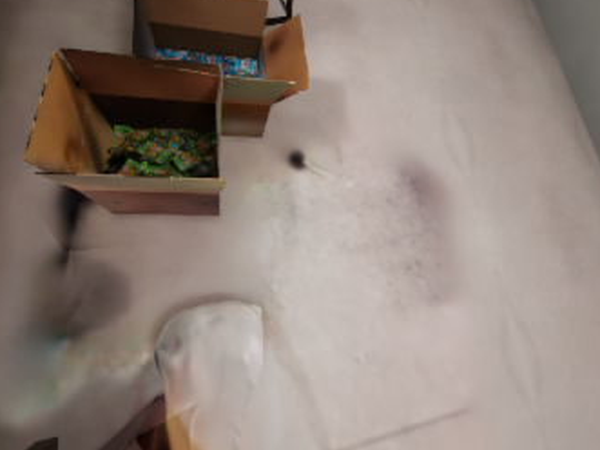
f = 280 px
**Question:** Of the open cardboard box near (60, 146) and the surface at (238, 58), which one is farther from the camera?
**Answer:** the surface at (238, 58)

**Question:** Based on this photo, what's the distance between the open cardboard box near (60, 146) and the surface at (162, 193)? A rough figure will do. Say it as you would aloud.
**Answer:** twenty-three centimetres

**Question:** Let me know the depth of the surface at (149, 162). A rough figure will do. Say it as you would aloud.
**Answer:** eighty centimetres

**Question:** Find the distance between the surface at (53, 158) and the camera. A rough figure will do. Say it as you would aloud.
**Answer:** fifty-nine centimetres

